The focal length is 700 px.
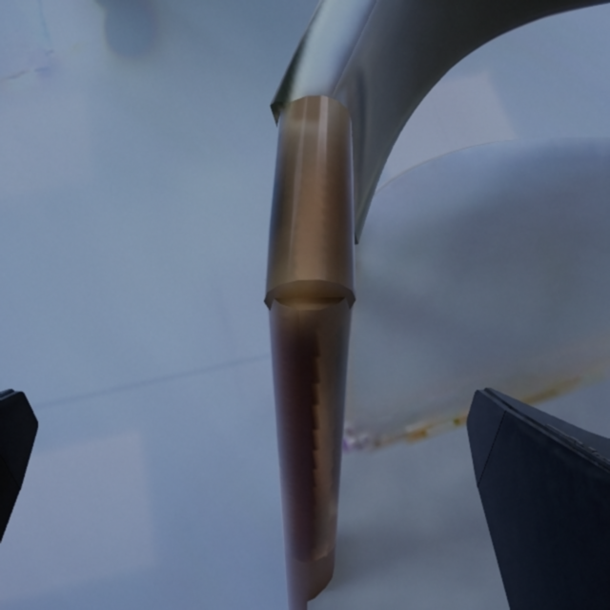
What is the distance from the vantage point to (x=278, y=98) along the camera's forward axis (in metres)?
0.261

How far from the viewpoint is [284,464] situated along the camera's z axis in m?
0.301

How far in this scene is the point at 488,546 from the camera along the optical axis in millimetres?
387

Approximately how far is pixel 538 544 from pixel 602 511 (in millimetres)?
23

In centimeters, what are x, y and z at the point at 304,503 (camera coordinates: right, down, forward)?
(0.0, 9.0, 31.6)

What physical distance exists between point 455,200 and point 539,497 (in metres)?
0.403

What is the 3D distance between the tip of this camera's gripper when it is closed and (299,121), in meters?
0.142

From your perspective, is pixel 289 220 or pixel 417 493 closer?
pixel 289 220

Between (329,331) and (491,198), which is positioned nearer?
(329,331)

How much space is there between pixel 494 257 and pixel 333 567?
0.222 meters

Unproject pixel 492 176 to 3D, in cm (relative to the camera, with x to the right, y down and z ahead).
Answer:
(13.2, -9.0, 49.3)

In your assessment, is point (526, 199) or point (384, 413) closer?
point (384, 413)

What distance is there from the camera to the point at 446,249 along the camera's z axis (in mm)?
469

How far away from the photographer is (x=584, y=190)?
48.5cm

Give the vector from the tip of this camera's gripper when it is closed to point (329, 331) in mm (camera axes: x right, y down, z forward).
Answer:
(19, -6, 98)

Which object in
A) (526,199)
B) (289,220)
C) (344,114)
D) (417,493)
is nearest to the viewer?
(289,220)

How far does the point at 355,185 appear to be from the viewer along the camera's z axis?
33.1cm

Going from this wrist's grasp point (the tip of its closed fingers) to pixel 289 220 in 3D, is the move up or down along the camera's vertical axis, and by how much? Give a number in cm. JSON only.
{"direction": "up", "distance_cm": 4.2}

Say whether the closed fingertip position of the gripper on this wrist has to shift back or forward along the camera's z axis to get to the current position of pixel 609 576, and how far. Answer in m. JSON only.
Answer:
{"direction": "back", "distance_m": 0.052}

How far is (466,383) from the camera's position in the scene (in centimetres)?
42.8

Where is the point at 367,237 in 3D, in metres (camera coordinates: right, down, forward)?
(0.043, -0.046, 0.482)

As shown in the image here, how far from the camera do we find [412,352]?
43.9cm

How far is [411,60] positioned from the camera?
0.358 meters

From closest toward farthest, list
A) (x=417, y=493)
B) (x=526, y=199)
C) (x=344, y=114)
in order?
(x=344, y=114), (x=417, y=493), (x=526, y=199)

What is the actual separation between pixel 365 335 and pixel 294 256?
9.26 inches

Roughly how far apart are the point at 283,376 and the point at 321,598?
0.193 m

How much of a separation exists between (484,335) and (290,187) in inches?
9.59
